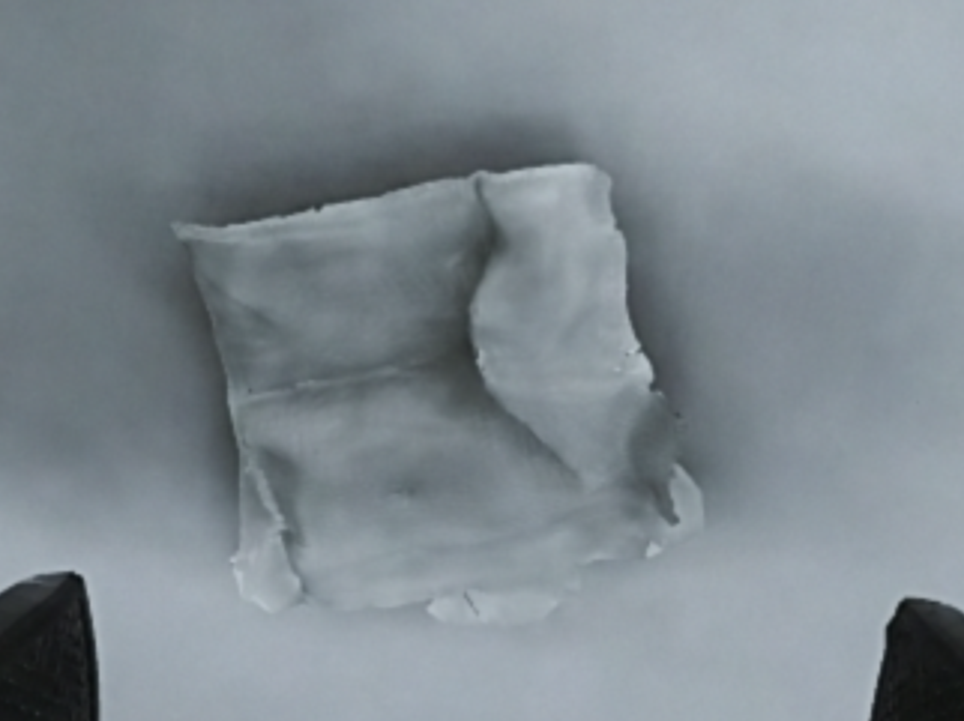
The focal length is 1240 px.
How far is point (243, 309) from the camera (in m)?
0.139
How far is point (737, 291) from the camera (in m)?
0.146
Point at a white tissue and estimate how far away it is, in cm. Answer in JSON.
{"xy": [393, 399], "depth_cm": 14.7}
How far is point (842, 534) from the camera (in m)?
0.169
